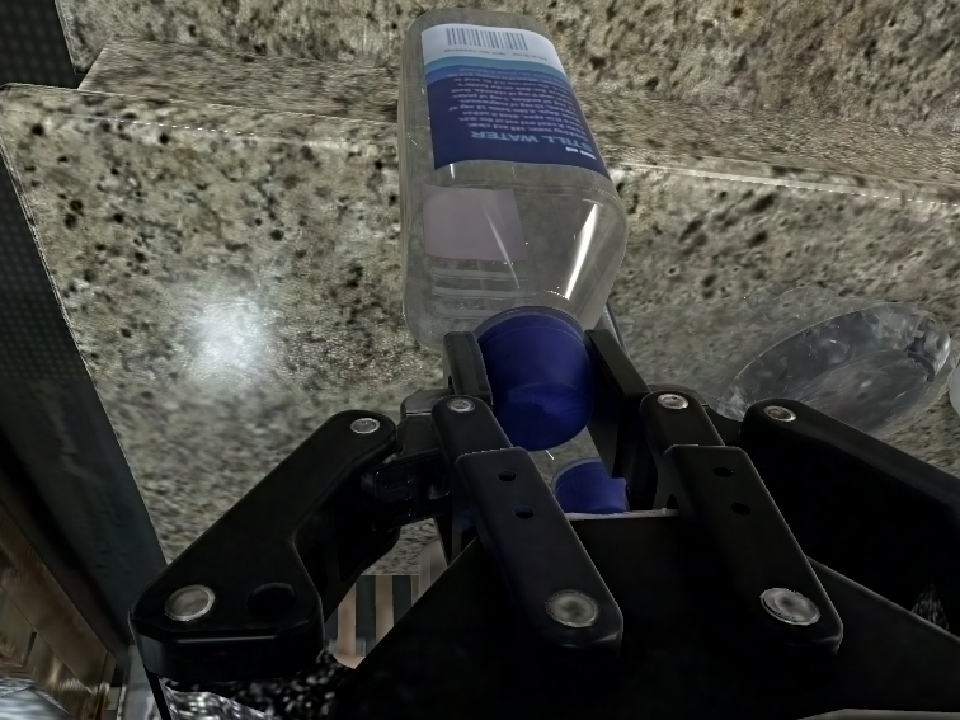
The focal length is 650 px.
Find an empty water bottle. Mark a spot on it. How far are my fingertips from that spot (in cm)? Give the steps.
Where the fingertips would meet: at (523, 366), depth ≈ 17.2 cm
Empty water bottle: at (479, 141), depth ≈ 17.7 cm
Forward = object depth − fingertip depth = 17.7 − 17.2 = 0.5 cm
Right of the fingertips ≈ -1.1 cm
Down from the fingertips ≈ -6.2 cm
Straight-line distance = √(forward² + right² + down²) = √(0.5² + (-1.1)² + (-6.2)²) = 6.3 cm
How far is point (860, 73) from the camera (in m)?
0.43
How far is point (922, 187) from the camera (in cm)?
37.4
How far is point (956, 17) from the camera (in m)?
0.41
